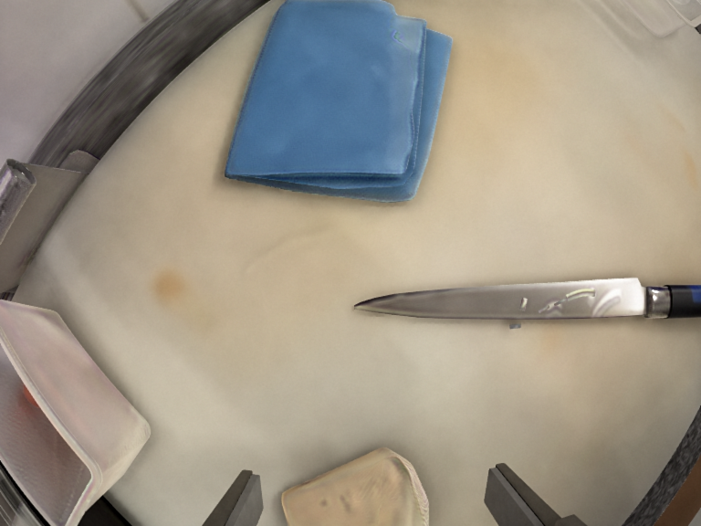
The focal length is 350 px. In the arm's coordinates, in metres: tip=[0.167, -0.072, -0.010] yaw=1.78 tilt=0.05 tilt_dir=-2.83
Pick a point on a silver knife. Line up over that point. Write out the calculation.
Silver knife: at (668, 297)
Where the gripper would land: (368, 433)
Error right in the picture ~ 0.218 m
Error up in the picture ~ 0.071 m
Picture right, in the arm's axes = (cos(yaw), sin(yaw)) = (cos(1.78), sin(1.78)) = (-0.208, 0.978)
Picture up, in the arm's axes = (-sin(yaw), cos(yaw)) = (-0.978, -0.208)
Move = error right * picture right + error up * picture up = 0.218 * (-0.208, 0.978) + 0.071 * (-0.978, -0.208) = (-0.115, 0.198) m
New position = tip + move = (0.167, -0.072) + (-0.115, 0.198) = (0.052, 0.126) m
Length of the move = sqrt((-0.115)**2 + 0.198**2) = 0.229 m
Lined up before moving (within 0.02 m)? 0.229 >= 0.02, so no
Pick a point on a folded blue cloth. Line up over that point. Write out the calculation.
Folded blue cloth: at (339, 100)
Where the gripper would land: (368, 433)
Error right in the picture ~ -0.016 m
Error up in the picture ~ 0.193 m
Picture right, in the arm's axes = (cos(yaw), sin(yaw)) = (cos(1.78), sin(1.78)) = (-0.208, 0.978)
Picture up, in the arm's axes = (-sin(yaw), cos(yaw)) = (-0.978, -0.208)
Move = error right * picture right + error up * picture up = -0.016 * (-0.208, 0.978) + 0.193 * (-0.978, -0.208) = (-0.185, -0.056) m
New position = tip + move = (0.167, -0.072) + (-0.185, -0.056) = (-0.018, -0.128) m
Length of the move = sqrt((-0.185)**2 + (-0.056)**2) = 0.193 m
Lined up before moving (within 0.02 m)? 0.193 >= 0.02, so no
